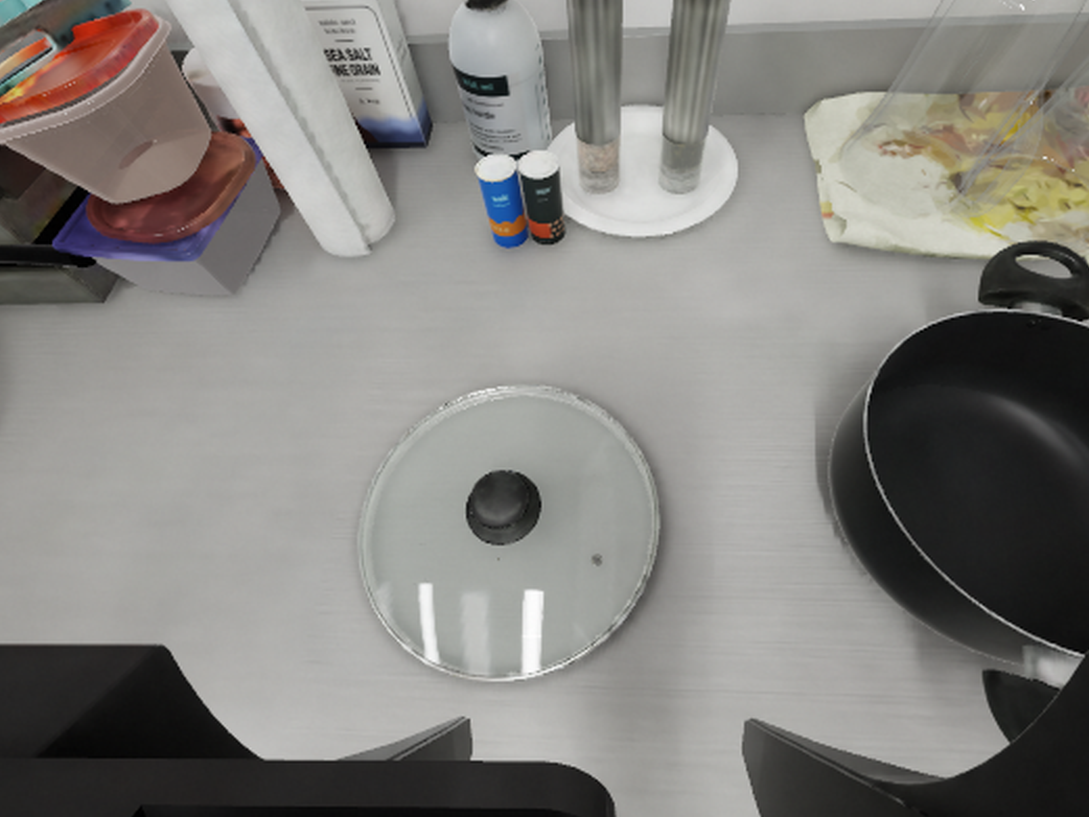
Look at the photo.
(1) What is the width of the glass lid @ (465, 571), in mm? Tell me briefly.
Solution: Looks like 243 millimetres.
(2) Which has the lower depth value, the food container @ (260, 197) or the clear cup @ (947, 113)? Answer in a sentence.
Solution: Pretty sure it's the clear cup.
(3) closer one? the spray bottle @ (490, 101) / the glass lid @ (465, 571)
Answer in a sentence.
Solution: That's the glass lid.
